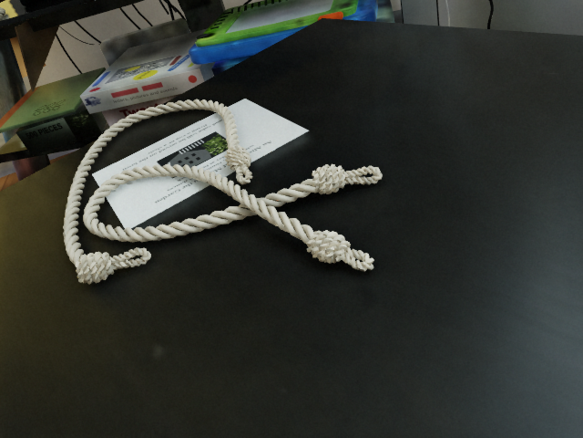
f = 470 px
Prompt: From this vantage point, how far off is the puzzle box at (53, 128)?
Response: Depth: 973 mm.

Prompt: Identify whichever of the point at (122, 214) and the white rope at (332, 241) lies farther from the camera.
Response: It's the point at (122, 214).

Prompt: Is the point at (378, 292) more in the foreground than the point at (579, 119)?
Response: Yes.

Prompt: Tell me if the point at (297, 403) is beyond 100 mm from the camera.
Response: Yes.

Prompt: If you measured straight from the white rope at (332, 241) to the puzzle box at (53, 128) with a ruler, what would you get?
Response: Around 884 mm, point to point.

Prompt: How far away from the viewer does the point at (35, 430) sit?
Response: It's roughly 248 mm from the lens.

